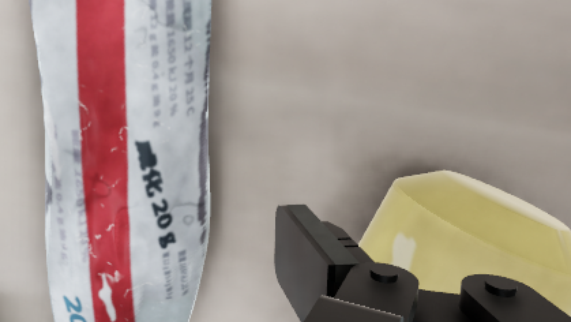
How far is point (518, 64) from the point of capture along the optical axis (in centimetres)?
20.6

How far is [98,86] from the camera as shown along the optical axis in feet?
0.507

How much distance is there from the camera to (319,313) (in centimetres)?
9.0

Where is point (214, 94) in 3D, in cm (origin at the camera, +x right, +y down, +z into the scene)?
(-2.4, -2.2, 18.0)

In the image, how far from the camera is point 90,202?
0.542 feet

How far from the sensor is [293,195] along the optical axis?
20.1cm

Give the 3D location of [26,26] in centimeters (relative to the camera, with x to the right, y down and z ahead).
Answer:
(-8.0, -4.1, 15.4)

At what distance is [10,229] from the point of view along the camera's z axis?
0.176 meters

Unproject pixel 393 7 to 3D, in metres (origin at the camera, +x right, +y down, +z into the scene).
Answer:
(0.031, -0.049, 0.187)

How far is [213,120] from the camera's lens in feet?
0.600

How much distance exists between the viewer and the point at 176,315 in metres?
0.192

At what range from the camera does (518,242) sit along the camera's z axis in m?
0.165
